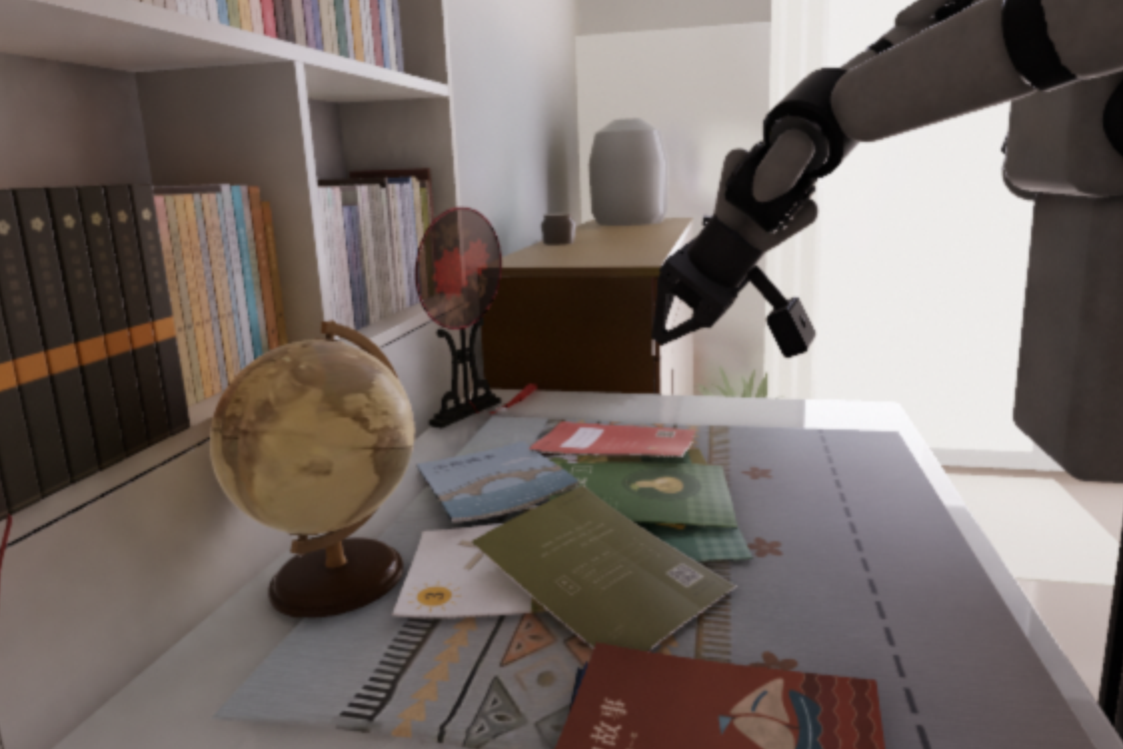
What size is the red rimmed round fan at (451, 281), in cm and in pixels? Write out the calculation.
Real span ≈ 20.8 cm
Edges: (432, 319), (484, 216)
Span in pixels = √((484 - 432)² + (319 - 216)²) = 115 px
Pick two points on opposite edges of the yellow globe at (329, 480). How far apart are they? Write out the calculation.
Real span ≈ 27.4 cm
Edges: (274, 349), (379, 597)
Span in pixels = √((379 - 274)² + (597 - 349)²) = 269 px
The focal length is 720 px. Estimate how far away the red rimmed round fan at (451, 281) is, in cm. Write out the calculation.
Distance from the camera = focal length · real span / span in pixels = 720 · 20.8 / 115 = 130.2 cm
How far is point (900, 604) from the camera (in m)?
0.69
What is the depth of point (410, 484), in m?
1.01
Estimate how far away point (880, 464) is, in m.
1.01
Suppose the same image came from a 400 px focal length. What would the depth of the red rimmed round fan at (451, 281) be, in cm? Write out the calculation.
Distance from the camera = focal length · real span / span in pixels = 400 · 20.8 / 115 = 72.3 cm
